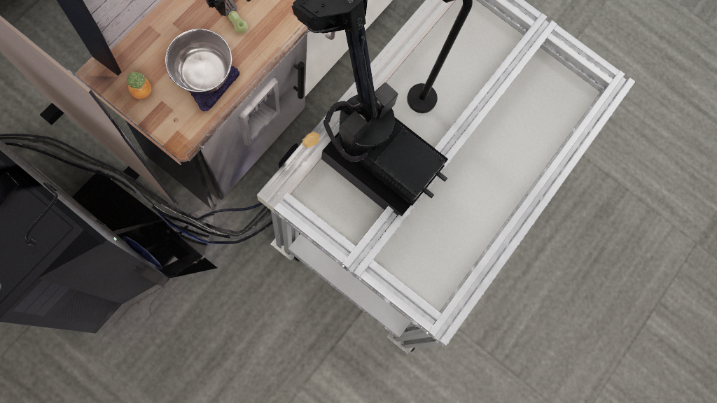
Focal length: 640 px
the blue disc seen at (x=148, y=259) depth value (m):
1.34
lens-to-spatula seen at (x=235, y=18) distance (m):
1.21
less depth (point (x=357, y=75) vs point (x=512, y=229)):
point (x=357, y=75)
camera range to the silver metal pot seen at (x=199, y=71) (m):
1.18
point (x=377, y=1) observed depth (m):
1.70
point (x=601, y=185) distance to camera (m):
1.78
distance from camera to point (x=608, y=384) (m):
1.65
